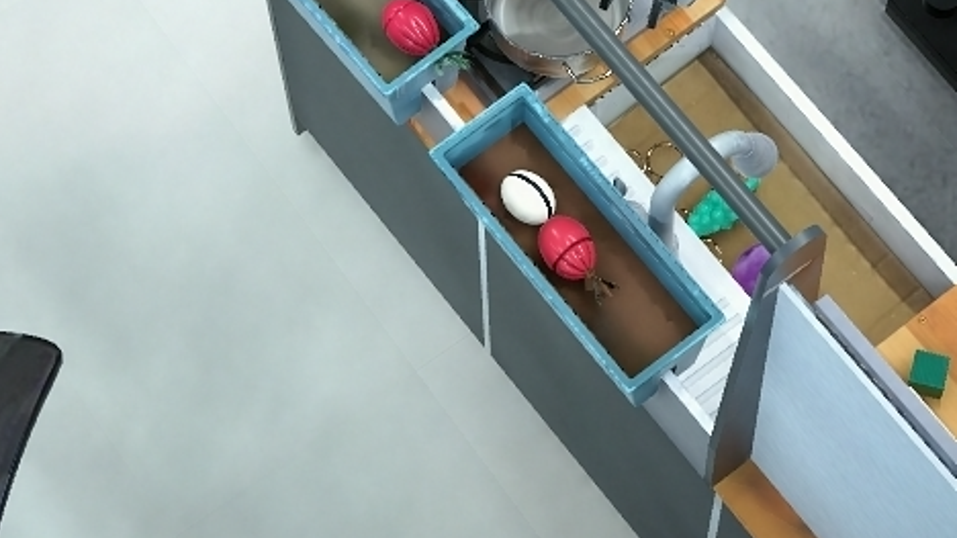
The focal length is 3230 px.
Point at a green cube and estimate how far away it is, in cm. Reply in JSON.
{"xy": [923, 367], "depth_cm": 268.7}
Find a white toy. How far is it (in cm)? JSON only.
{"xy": [536, 209], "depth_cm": 264.1}
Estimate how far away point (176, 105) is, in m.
3.48
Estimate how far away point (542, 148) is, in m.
2.68
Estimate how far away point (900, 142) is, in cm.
340.6
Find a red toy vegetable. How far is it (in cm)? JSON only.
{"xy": [575, 256], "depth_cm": 260.9}
